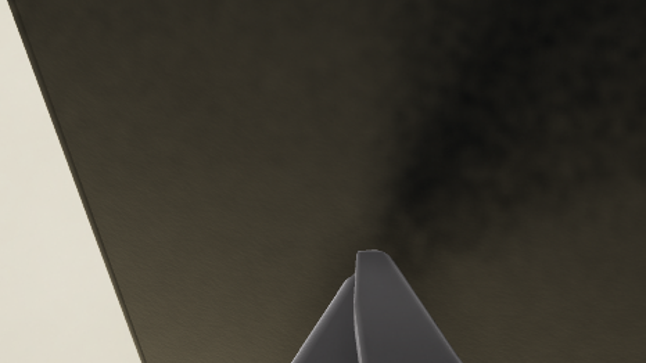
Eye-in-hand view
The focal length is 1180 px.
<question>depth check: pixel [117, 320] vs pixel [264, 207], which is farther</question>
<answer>Probably pixel [117, 320].</answer>
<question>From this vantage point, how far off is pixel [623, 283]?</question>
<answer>The depth is 11.4 centimetres.</answer>
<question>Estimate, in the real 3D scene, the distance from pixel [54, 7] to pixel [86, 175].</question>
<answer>approx 2.5 centimetres</answer>
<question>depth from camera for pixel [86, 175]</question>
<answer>Depth: 13.1 centimetres.</answer>
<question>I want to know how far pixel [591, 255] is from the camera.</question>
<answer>11.2 centimetres from the camera.</answer>
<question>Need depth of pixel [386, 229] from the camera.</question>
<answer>It's about 12.0 centimetres away.</answer>
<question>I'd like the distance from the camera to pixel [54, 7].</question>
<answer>Around 11.1 centimetres.</answer>
